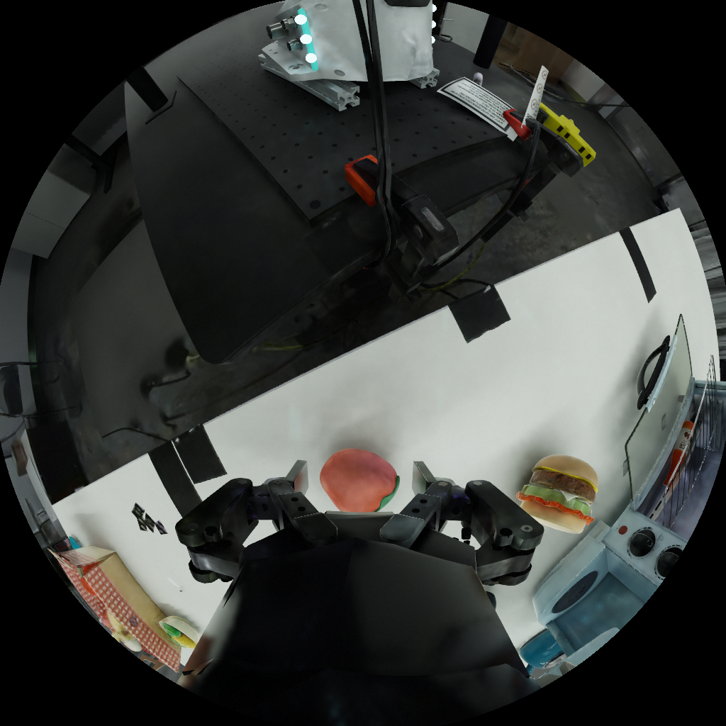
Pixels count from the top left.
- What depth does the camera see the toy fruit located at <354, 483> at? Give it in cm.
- 15.4 cm
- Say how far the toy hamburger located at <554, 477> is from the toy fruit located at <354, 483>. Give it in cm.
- 16.2 cm
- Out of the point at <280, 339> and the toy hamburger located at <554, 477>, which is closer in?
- the toy hamburger located at <554, 477>
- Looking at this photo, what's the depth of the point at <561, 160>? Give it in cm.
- 15.1 cm
